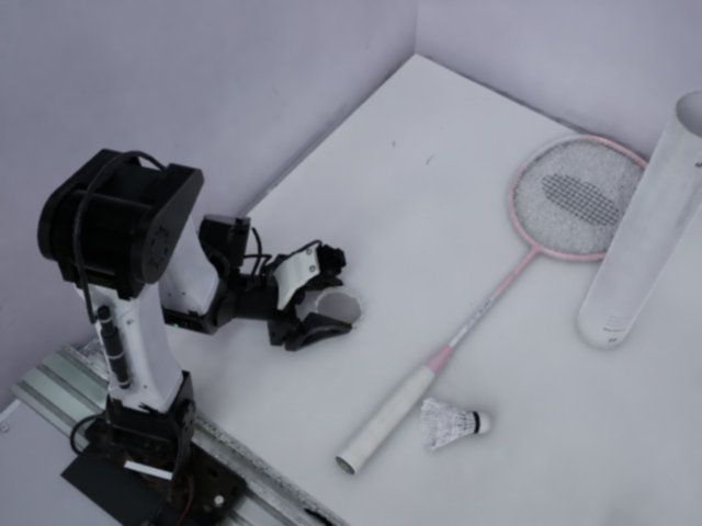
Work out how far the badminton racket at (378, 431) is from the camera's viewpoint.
Around 38 inches.
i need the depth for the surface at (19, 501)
It's about 36 inches away.
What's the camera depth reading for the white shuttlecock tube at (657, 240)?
Roughly 34 inches.
